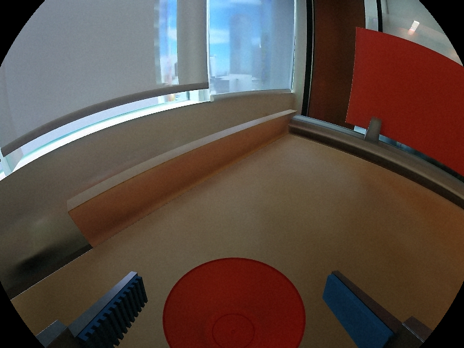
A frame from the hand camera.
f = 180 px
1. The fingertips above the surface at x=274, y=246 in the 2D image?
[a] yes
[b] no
b
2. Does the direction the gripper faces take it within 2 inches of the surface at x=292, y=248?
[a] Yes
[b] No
b
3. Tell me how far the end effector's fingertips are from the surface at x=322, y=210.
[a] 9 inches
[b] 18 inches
a
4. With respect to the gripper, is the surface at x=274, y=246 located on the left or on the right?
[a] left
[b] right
b
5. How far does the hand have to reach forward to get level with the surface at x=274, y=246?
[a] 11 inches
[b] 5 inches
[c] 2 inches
b
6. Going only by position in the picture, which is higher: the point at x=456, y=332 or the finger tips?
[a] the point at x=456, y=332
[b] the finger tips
b
